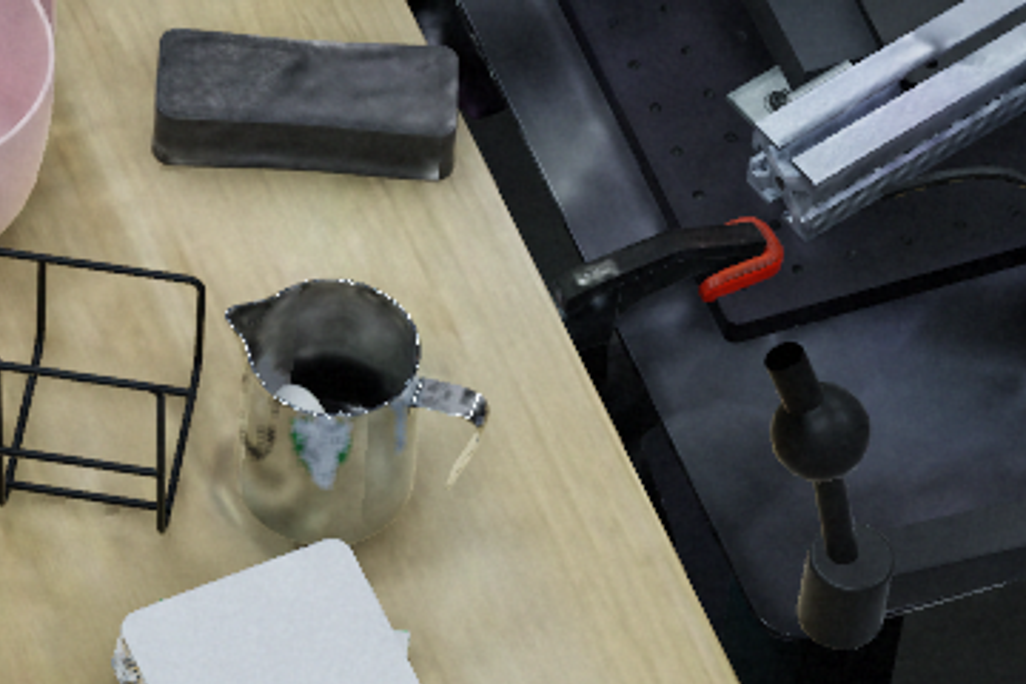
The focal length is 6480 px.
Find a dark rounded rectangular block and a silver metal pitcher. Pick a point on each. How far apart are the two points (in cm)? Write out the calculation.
Dark rounded rectangular block: at (389, 121), depth ≈ 269.9 cm
Silver metal pitcher: at (326, 351), depth ≈ 261.6 cm
Gap in the image plane ≈ 10.1 cm
Depth gap = 269.9 - 261.6 = 8.3 cm
Distance = √(gap in the image plane² + depth gap²) = √(10.1² + 8.3²) = 13.1 cm
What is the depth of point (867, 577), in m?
2.196
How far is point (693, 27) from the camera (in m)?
2.819
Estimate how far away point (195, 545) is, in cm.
260.1
